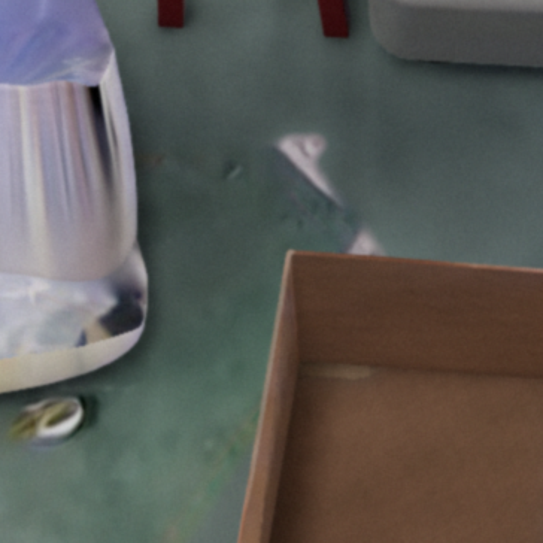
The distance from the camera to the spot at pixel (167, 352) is 438 cm.
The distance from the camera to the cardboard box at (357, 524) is 429 cm.
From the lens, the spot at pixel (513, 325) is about 414 cm away.
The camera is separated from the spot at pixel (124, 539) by 430 cm.
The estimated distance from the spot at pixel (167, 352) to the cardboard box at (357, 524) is 34 cm.
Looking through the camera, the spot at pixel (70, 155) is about 409 cm away.
